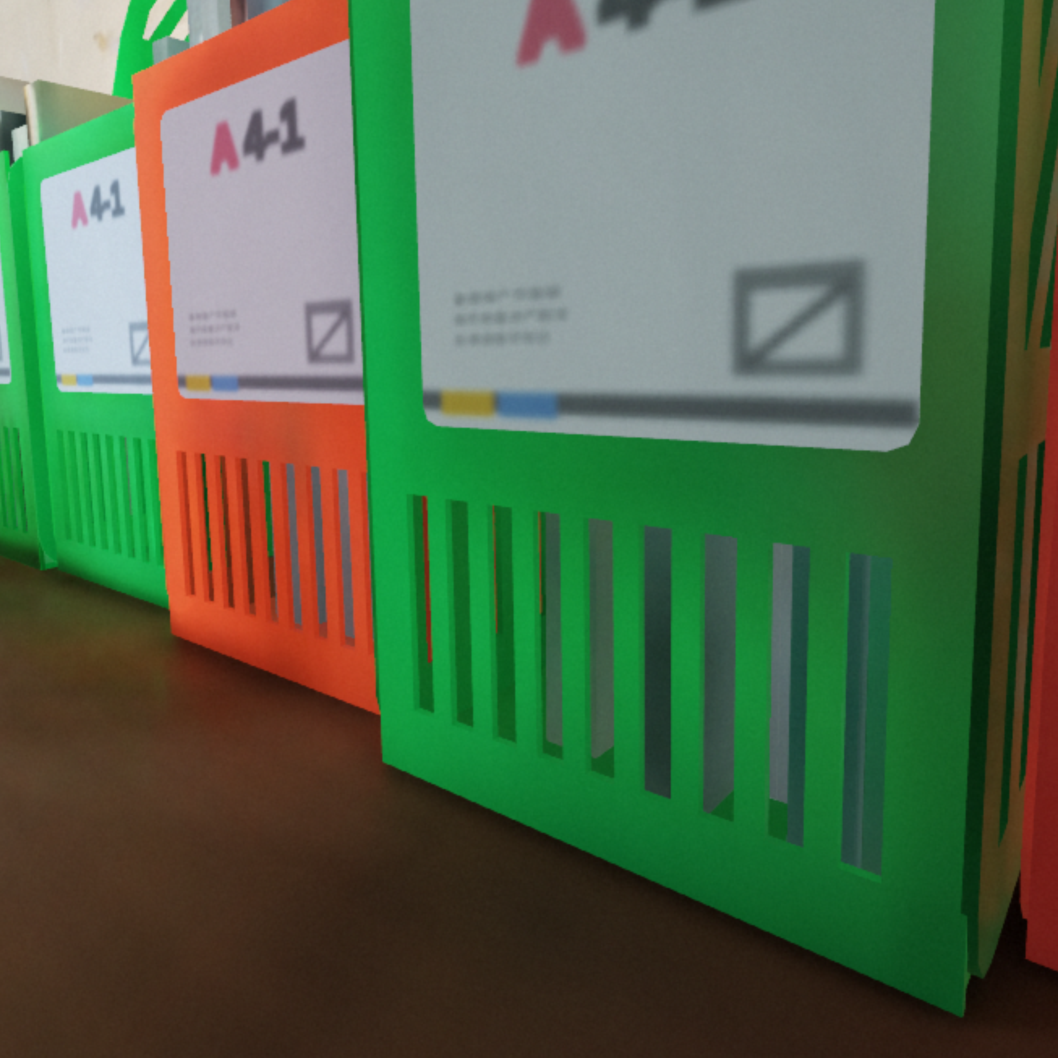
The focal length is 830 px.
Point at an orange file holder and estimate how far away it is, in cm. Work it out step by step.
Pixel: (289, 279)
Edge pixels: (240, 24), (267, 670)
Size in the image = sqrt((267 - 240)^2 + (670 - 24)^2) = 647 px
Actual size ≈ 14.5 cm
Distance from the camera = focal length * actual size / size in the image = 830 * 14.5 / 647 = 18.6 cm
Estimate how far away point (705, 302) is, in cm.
10.2
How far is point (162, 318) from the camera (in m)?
0.212
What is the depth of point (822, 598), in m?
0.097
